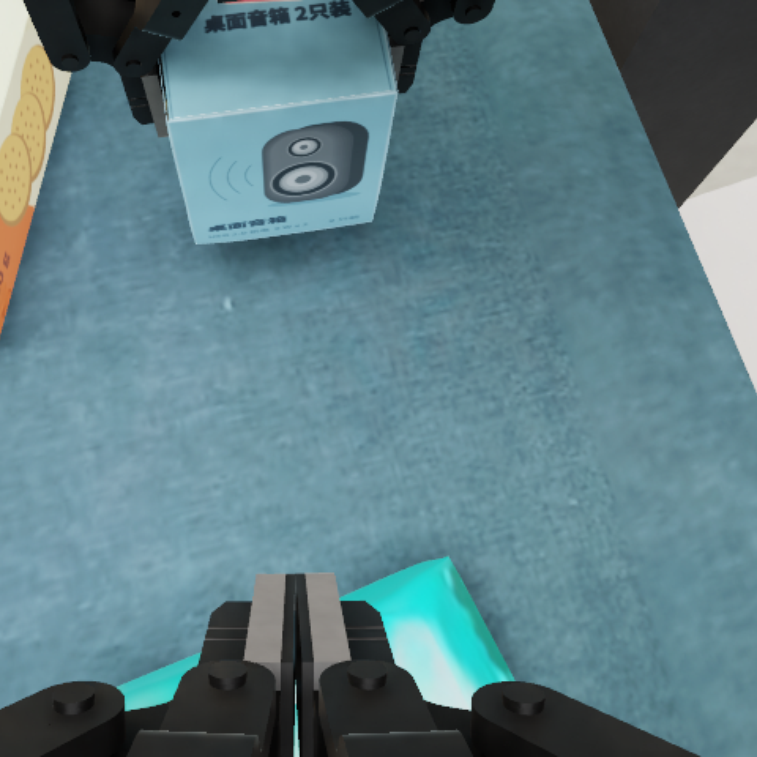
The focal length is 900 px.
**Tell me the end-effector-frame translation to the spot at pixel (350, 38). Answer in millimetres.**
right: 18, then up: 130, then forward: 144

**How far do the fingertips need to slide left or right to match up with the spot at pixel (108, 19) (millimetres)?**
left: 56

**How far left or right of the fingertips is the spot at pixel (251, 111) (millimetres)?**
left: 13

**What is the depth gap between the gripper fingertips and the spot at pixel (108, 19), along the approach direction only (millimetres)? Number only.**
138

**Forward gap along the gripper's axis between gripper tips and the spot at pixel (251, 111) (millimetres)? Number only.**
133

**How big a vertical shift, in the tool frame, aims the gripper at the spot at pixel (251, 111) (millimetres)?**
up: 107

